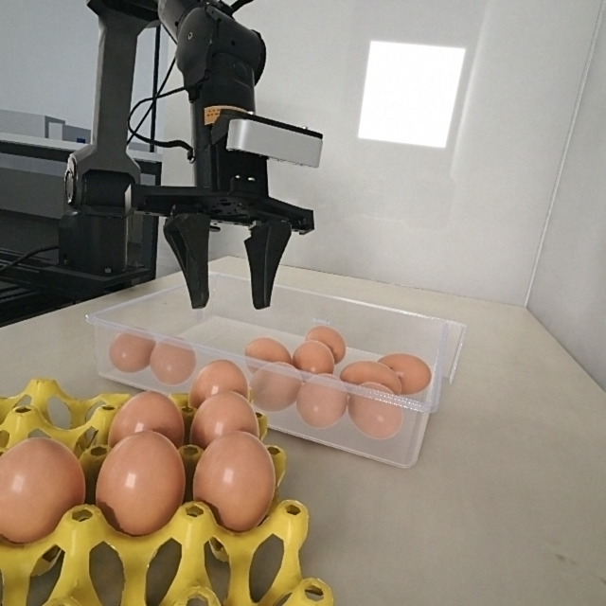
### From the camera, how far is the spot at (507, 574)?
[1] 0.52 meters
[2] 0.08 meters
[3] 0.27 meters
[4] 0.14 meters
[3]

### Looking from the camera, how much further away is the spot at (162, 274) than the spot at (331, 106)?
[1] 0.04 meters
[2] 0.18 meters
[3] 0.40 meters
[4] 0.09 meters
[2]

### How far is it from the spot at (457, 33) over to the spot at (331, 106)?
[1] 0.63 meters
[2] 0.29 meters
[2]

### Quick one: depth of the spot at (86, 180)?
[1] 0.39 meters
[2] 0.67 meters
[2]

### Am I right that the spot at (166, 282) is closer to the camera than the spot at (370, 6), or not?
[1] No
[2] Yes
[2]

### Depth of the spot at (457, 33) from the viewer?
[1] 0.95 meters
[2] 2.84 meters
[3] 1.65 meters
[1]

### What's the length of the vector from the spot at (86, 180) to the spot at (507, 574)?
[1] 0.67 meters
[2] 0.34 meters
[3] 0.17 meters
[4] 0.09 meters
[1]

